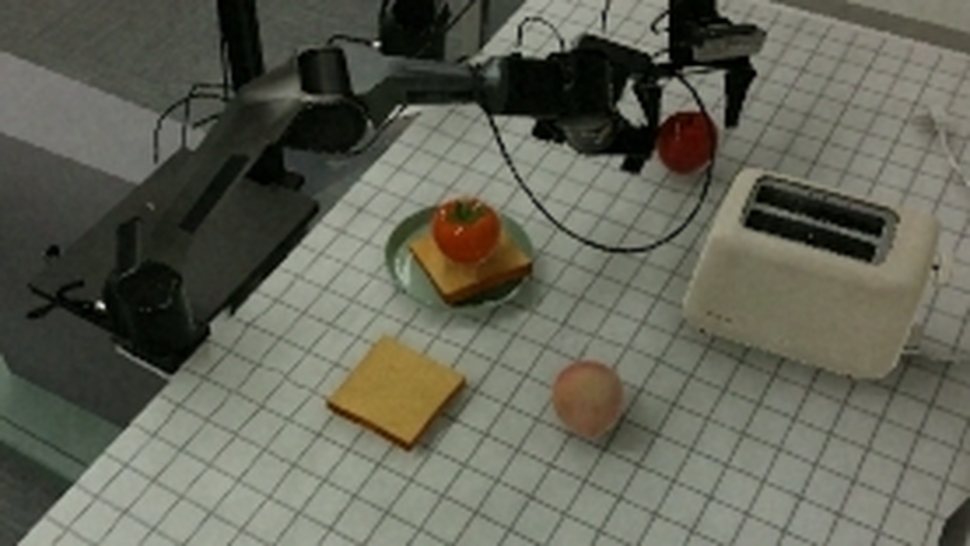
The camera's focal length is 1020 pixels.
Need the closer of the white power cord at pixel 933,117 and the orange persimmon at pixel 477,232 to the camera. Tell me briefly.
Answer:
Should be the orange persimmon.
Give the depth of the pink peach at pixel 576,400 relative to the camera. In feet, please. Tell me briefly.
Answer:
Close to 3.5 ft.
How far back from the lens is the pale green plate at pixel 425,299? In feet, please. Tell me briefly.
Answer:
Its depth is about 4.1 ft.
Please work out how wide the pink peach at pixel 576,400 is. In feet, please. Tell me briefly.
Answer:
Around 0.2 ft across.
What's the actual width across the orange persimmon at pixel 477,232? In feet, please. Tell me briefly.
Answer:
That'd be about 0.3 ft.
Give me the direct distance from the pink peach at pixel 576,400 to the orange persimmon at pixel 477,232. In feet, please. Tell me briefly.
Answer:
Looks like 0.8 ft.
